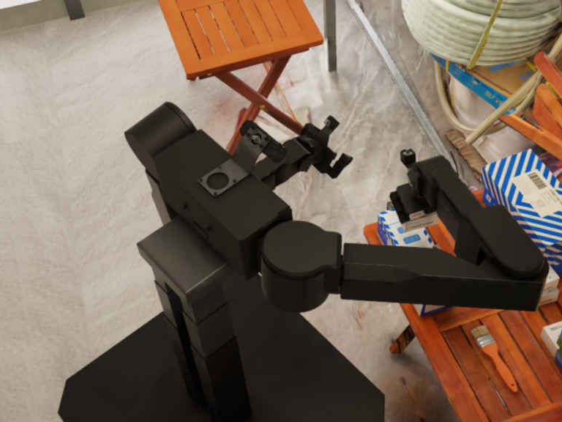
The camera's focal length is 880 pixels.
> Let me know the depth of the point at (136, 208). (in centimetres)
278
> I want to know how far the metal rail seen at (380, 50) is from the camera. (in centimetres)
315
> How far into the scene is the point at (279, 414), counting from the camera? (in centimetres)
203
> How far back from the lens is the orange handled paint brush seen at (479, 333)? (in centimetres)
183
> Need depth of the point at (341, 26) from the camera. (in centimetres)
326
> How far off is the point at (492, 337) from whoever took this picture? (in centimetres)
184
